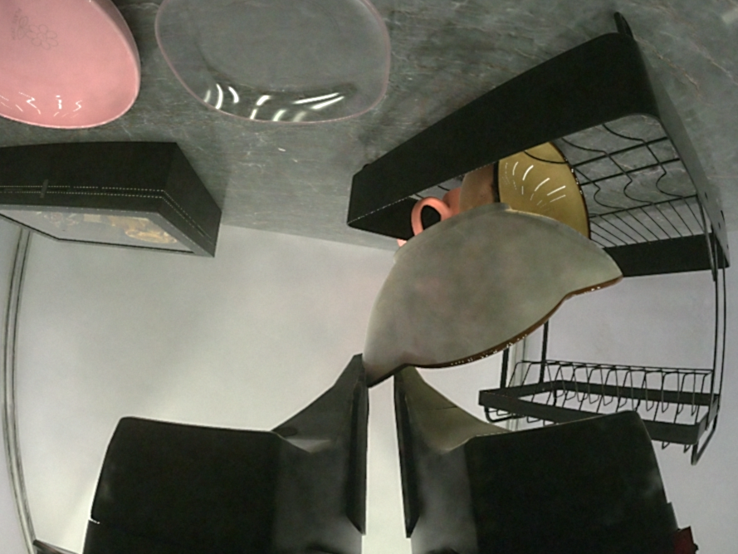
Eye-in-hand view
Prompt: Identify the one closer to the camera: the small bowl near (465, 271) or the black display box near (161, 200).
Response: The small bowl

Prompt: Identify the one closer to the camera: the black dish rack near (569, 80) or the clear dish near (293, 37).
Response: The black dish rack

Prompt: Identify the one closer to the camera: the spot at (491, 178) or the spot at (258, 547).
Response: The spot at (258, 547)

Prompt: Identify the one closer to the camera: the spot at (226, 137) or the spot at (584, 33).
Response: The spot at (584, 33)

